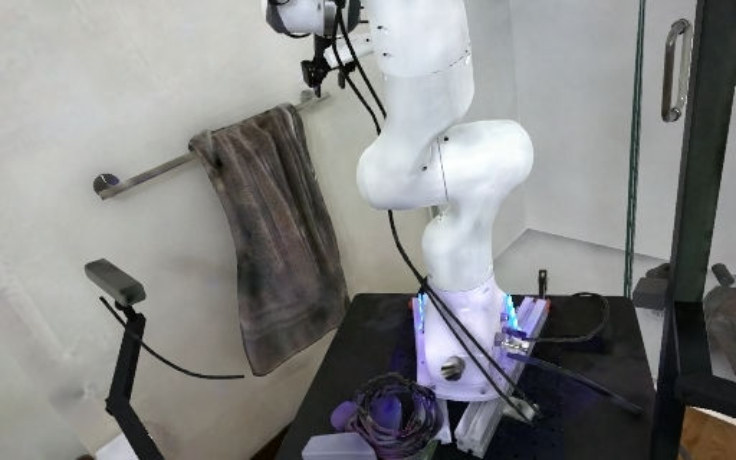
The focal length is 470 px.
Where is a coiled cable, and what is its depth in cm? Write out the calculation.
Location: (401, 385)
Edges: (371, 446), (418, 383)
Apparent size = sqrt((418 - 371)^2 + (446 - 383)^2) = 79 px
True size: about 11.9 cm
Depth = focal length * true size / apparent size = 470 * 11.9 / 79 = 70.8 cm
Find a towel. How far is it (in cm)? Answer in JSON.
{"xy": [245, 158], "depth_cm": 123.8}
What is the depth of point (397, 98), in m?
0.560
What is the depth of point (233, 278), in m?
1.368
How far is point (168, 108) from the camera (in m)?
1.145
